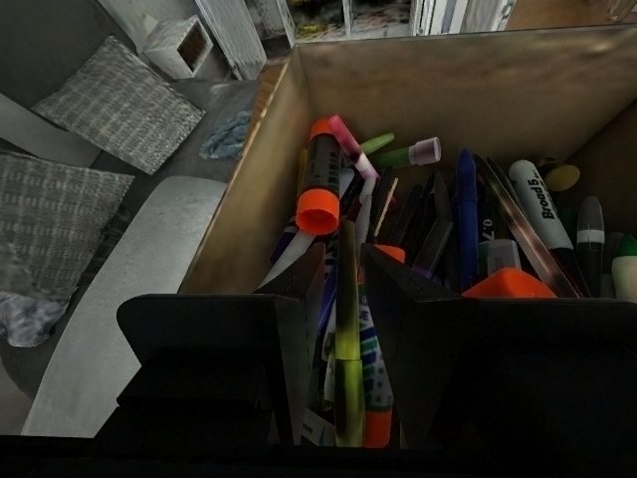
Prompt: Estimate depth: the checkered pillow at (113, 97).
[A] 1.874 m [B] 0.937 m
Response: B

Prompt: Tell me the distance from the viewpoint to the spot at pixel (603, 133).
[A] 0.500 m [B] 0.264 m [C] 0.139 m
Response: C

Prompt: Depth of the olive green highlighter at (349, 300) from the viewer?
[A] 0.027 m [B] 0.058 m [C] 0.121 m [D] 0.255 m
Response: C

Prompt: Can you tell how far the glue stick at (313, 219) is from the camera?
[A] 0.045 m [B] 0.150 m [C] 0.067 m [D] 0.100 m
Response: B

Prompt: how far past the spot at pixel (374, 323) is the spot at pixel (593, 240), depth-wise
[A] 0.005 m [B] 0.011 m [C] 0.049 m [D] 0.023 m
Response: D

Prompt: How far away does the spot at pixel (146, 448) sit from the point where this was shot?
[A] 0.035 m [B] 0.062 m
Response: A

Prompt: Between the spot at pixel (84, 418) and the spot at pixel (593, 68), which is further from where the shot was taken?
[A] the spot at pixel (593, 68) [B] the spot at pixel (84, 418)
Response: B

